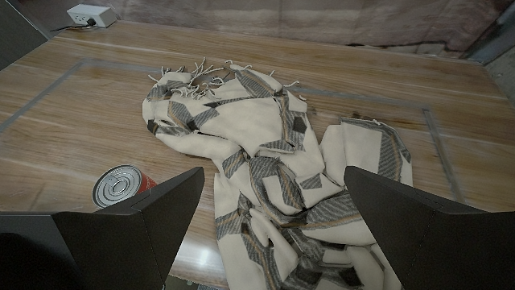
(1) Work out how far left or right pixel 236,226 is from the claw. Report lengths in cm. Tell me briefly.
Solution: Looks like 4.8 centimetres left.
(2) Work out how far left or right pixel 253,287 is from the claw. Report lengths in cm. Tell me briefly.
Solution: Looks like 1.7 centimetres left.
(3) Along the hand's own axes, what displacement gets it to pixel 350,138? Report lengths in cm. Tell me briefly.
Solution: It's 18.2 centimetres right, 6.6 centimetres down and 26.4 centimetres forward.
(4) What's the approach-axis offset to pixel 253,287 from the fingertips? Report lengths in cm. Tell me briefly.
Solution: Approximately 7.2 centimetres.
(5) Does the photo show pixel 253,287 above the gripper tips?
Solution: No.
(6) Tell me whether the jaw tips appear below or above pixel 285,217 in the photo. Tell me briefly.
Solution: In the photo, the jaw tips are above pixel 285,217.
